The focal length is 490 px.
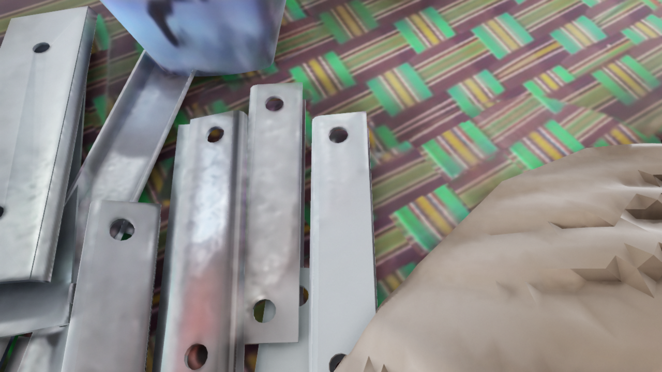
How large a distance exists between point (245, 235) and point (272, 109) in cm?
8.9

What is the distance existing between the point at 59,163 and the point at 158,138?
0.051 metres

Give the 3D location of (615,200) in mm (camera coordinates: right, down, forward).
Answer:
(96, 5, 164)

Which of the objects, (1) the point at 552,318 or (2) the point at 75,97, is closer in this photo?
(1) the point at 552,318

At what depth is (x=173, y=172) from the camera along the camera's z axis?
0.258 metres

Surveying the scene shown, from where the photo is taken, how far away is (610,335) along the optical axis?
8.3cm

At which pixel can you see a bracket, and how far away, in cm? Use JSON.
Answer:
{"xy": [273, 143], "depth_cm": 26.3}

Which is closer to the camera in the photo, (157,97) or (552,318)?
(552,318)

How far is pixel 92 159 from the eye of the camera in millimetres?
255

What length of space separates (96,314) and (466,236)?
0.171 m

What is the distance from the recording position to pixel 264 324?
0.717 ft

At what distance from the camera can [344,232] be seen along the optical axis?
0.779 feet

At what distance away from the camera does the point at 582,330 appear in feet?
0.279

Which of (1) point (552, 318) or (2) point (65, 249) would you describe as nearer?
(1) point (552, 318)

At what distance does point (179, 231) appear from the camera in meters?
0.237

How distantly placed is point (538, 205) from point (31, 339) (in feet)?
0.720

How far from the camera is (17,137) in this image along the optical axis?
0.803 ft

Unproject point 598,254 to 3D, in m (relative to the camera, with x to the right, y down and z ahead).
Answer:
(0.063, 0.016, 0.115)
